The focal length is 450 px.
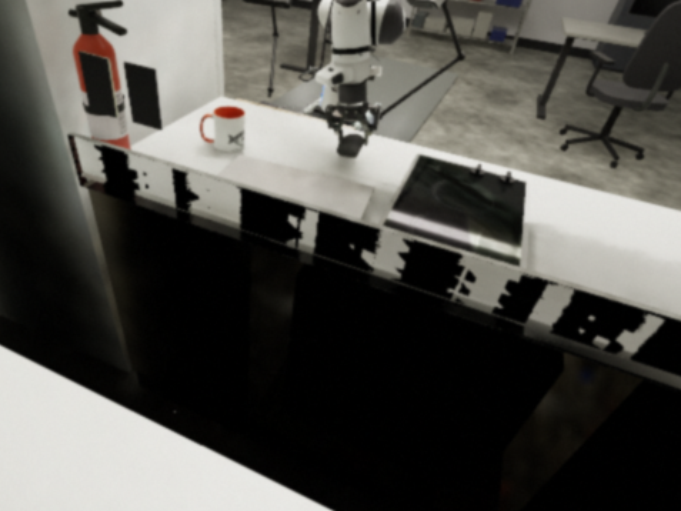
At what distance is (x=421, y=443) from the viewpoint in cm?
123.9

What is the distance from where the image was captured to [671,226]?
1.172 metres

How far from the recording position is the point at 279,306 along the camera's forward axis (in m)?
1.311

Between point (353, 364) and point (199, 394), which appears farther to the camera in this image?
point (199, 394)

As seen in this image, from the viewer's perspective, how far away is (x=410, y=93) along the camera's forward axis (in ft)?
5.104

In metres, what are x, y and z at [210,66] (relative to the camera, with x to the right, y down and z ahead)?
(-0.448, -0.649, 1.498)

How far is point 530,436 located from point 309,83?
5.473 feet

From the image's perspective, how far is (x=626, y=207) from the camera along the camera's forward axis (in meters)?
1.218

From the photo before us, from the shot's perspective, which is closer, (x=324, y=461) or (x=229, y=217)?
(x=229, y=217)

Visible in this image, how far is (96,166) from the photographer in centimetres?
97.7

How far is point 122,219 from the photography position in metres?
1.051

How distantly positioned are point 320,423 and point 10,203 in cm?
112.6

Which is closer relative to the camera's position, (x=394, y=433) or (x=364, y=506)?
(x=394, y=433)

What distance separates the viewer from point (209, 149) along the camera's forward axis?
117.6 centimetres

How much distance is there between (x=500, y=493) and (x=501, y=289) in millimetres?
856

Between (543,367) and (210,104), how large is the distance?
46.80 inches

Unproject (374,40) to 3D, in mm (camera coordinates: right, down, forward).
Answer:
(80, -524, 1105)
